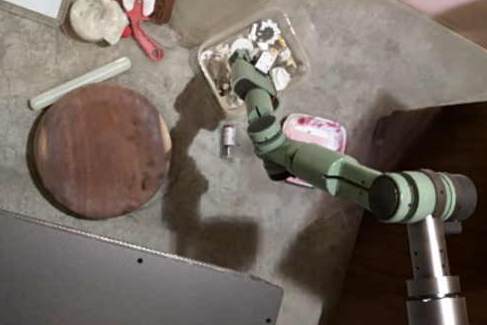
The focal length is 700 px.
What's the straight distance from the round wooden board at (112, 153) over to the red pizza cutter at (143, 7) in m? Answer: 0.32 meters
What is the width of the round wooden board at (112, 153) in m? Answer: 0.28 meters
